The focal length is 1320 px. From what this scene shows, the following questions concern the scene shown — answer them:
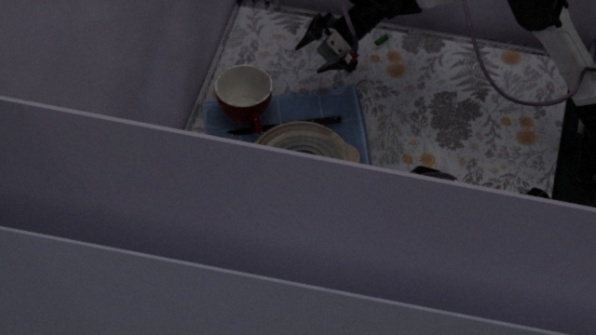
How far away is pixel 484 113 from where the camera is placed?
2602mm

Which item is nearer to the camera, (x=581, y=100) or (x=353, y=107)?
(x=581, y=100)

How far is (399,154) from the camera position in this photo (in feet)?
8.326

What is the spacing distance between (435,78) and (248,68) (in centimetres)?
38.4

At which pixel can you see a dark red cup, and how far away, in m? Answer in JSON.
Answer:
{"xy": [253, 87], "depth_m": 2.607}

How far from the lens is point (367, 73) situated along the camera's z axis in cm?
267.4

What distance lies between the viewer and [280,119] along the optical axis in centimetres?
259.3

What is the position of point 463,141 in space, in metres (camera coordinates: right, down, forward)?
(0.320, -0.050, 2.556)

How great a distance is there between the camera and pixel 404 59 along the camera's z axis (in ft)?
8.857

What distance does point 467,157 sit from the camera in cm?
253.1

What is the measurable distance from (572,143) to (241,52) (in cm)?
69.2

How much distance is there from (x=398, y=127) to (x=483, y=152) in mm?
174

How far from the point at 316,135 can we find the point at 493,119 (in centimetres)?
35.3

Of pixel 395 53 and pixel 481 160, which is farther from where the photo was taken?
pixel 395 53

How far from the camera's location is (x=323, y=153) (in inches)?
99.41

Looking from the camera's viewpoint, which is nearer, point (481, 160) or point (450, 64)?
point (481, 160)

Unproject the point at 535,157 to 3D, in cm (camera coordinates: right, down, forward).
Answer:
(45.6, -1.9, 253.0)

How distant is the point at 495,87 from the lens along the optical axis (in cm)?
224.1
